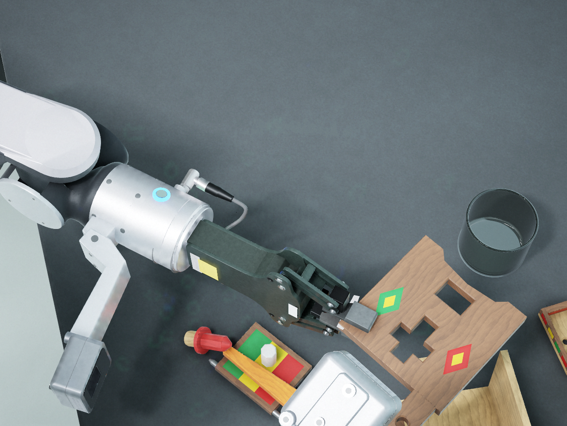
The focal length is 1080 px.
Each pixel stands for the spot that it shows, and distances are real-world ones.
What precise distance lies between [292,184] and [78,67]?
0.845ft

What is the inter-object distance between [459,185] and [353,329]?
31.1cm

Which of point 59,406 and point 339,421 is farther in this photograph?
point 59,406

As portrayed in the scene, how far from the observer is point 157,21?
3.719 ft

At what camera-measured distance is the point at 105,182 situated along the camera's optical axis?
807mm

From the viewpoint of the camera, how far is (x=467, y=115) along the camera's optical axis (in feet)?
3.547

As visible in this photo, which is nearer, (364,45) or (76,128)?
(76,128)

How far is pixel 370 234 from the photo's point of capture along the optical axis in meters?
1.017

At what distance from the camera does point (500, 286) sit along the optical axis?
39.06 inches

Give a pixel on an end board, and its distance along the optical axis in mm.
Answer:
(422, 282), 795 mm

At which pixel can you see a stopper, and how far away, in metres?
[205, 342], 0.942 metres

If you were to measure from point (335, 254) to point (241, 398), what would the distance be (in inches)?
6.42

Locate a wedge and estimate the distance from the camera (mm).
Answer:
(251,368), 936 mm

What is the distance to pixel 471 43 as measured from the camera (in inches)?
44.23

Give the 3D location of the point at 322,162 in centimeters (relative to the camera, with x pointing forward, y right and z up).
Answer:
(105.4, 3.8, 4.9)

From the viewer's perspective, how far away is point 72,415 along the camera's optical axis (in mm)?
1704

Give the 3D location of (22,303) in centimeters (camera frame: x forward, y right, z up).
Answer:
(179.4, -43.3, -15.0)

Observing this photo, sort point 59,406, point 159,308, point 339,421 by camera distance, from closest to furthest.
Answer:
point 339,421, point 159,308, point 59,406

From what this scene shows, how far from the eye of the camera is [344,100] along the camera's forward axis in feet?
3.572

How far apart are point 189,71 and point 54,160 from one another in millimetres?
337
